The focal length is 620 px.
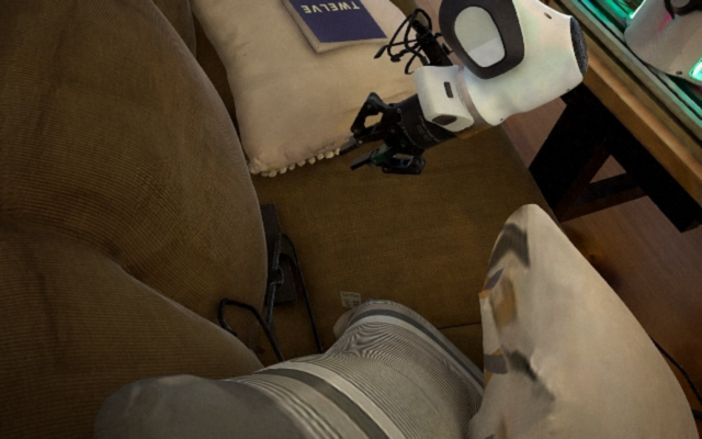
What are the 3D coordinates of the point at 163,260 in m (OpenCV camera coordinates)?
(-0.196, 0.043, 0.651)

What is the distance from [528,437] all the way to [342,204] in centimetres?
59.6

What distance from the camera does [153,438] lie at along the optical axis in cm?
32.0

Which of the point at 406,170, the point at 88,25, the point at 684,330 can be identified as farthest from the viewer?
the point at 684,330

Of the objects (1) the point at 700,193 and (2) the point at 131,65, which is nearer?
(2) the point at 131,65

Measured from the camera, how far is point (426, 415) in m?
0.525

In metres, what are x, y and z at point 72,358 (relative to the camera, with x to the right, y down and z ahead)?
(-0.195, 0.097, 0.436)

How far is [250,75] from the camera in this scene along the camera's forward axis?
1059 mm

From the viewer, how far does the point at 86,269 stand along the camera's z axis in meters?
0.512

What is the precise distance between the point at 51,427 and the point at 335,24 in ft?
2.868

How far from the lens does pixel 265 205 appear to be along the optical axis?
105.3 centimetres

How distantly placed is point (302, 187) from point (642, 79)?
1.927 ft

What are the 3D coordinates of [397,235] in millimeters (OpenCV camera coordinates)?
(79, 27, 1058)

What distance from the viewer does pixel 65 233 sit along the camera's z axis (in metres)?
0.528

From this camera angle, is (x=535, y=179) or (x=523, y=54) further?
(x=535, y=179)

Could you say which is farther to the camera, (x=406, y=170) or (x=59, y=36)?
(x=406, y=170)

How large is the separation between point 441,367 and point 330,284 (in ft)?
1.120

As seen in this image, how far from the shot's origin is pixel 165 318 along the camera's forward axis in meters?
0.538

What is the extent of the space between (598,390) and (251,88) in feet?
2.387

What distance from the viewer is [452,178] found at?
1155mm

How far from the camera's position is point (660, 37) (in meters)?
0.978

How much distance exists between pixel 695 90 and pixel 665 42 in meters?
0.097

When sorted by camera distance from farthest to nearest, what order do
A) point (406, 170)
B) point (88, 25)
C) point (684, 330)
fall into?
point (684, 330), point (406, 170), point (88, 25)
